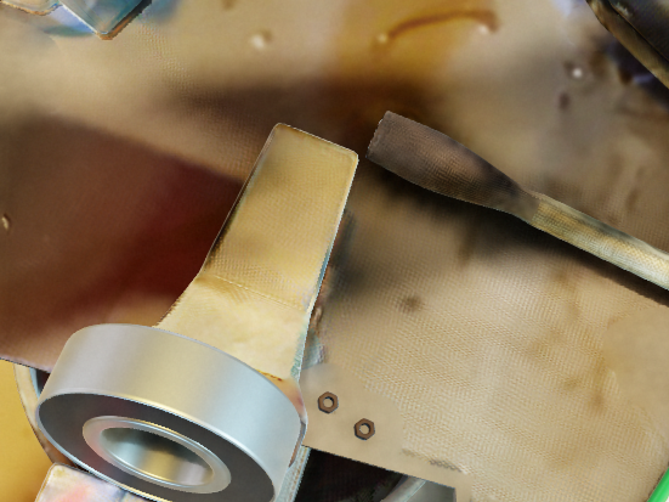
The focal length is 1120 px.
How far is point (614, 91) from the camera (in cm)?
51.6
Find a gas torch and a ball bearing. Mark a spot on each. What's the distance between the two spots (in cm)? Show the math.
Gas torch: at (478, 179), depth ≈ 46.4 cm
Ball bearing: at (234, 439), depth ≈ 26.2 cm
Gap across the image ≈ 10.9 cm
Depth gap = 46.4 - 26.2 = 20.2 cm
Straight-line distance = √(gap across the image² + depth gap²) = √(10.9² + 20.2²) = 23.0 cm
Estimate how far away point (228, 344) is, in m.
0.361
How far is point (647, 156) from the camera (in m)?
0.509
